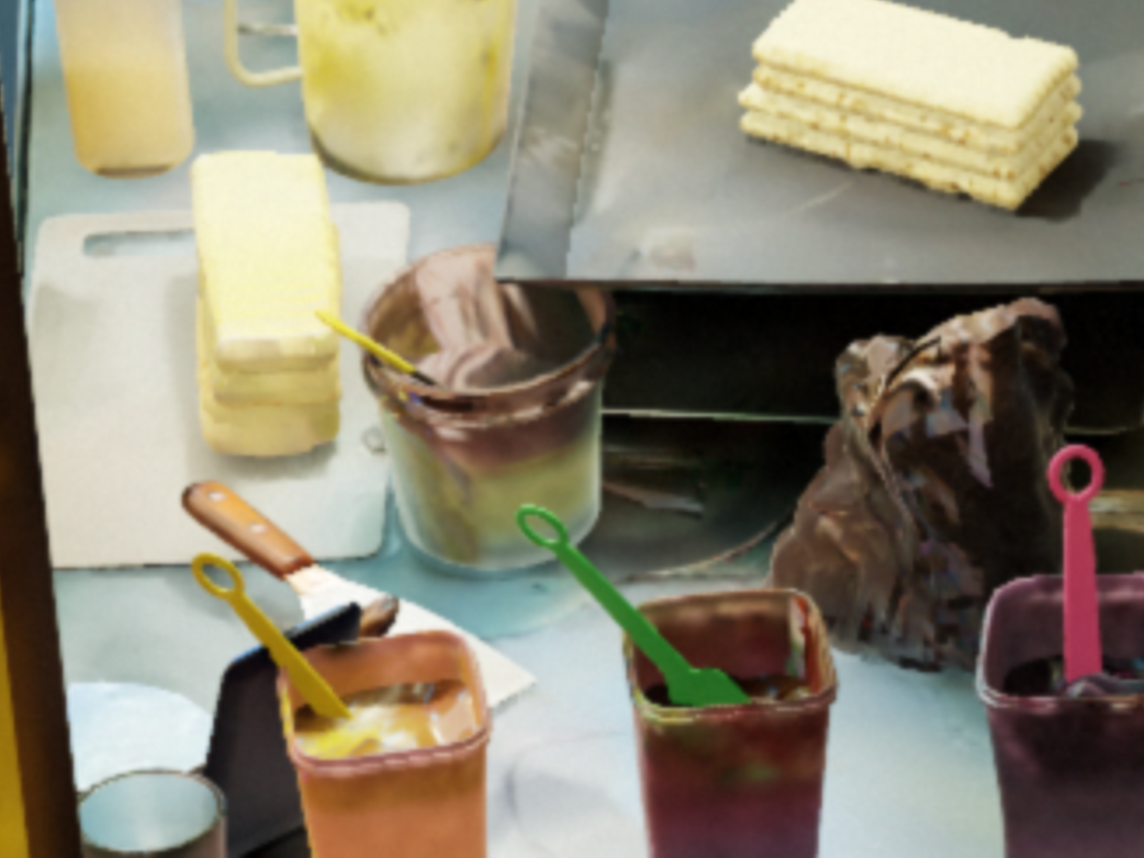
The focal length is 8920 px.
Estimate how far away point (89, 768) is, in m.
4.424
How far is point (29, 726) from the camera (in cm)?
416.2
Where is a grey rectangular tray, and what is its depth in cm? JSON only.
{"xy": [659, 26], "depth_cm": 474.7}
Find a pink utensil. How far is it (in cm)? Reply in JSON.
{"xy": [1089, 660], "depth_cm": 426.5}
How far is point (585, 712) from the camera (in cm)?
445.3
